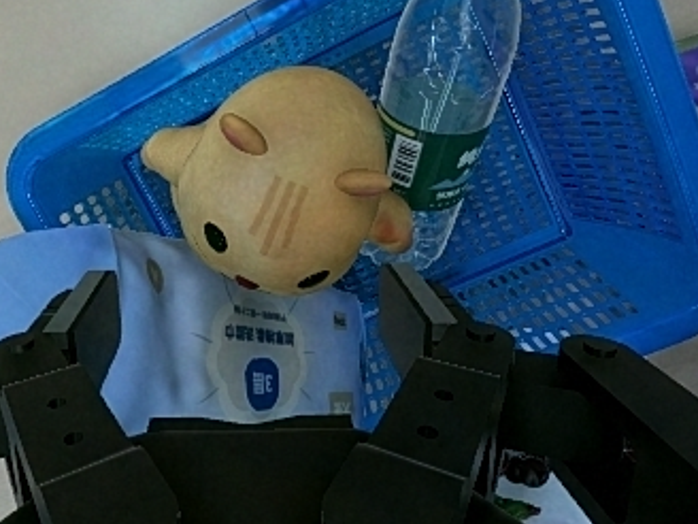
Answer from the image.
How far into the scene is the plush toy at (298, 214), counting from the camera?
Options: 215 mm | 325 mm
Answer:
215 mm
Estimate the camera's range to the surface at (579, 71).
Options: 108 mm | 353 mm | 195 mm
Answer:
353 mm
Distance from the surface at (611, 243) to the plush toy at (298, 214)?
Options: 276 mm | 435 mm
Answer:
276 mm
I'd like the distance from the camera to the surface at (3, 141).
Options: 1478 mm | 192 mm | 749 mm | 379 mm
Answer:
379 mm
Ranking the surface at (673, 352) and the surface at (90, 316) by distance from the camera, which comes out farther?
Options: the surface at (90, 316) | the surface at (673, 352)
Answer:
the surface at (673, 352)
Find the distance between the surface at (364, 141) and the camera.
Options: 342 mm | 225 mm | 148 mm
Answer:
225 mm
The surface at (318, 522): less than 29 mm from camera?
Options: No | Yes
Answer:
No
